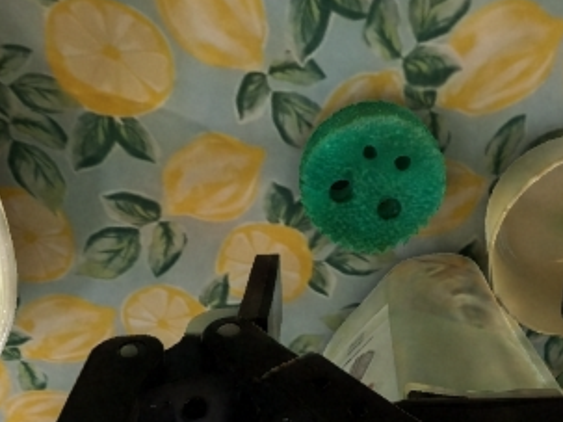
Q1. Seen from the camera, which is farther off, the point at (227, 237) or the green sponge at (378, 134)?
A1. The point at (227, 237)

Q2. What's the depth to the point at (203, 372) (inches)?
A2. 4.4 inches

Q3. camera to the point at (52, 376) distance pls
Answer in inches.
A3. 19.3 inches

